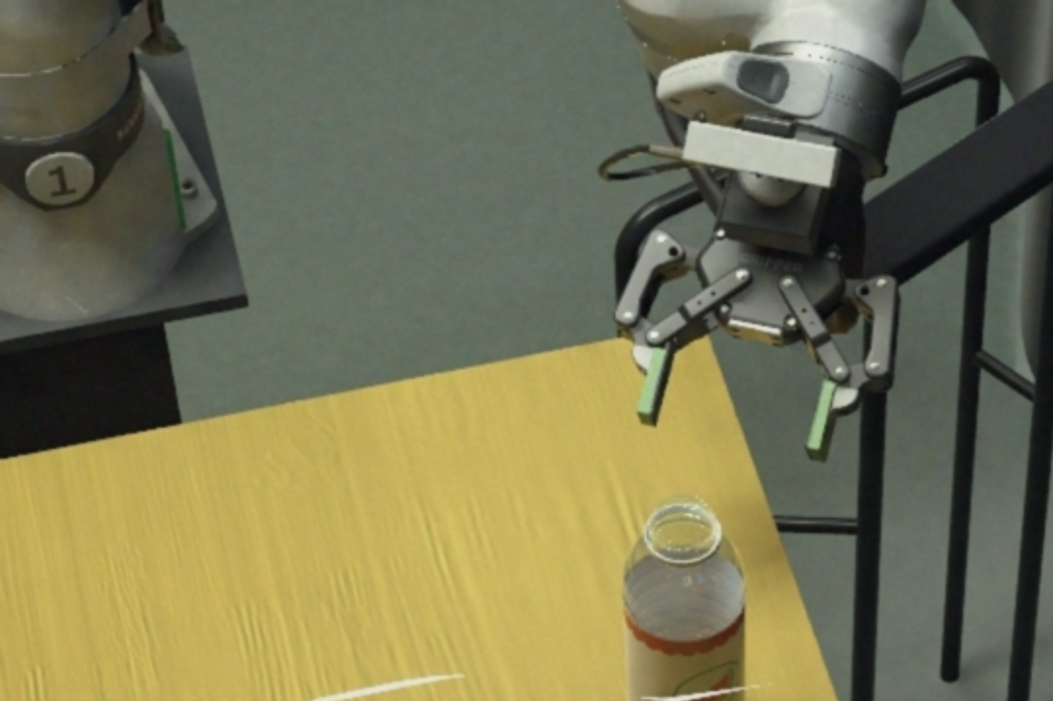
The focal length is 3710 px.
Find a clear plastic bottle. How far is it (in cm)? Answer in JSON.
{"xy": [673, 606], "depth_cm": 194.1}
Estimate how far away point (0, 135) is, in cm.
221.2
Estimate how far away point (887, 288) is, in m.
2.008
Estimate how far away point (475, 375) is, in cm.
226.7
